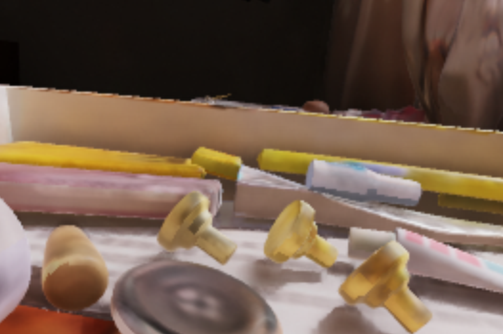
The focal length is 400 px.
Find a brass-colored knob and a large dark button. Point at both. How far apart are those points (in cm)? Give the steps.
Brass-colored knob: at (377, 291), depth ≈ 8.3 cm
Large dark button: at (173, 310), depth ≈ 7.1 cm
Gap in the image plane ≈ 4.1 cm
Depth gap = 8.3 − 7.1 = 1.2 cm
Distance = √(gap in the image plane² + depth gap²) = √(4.1² + 1.2²) = 4.3 cm
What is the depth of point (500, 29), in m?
0.455
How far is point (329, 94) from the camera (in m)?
0.900
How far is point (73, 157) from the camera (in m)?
0.140
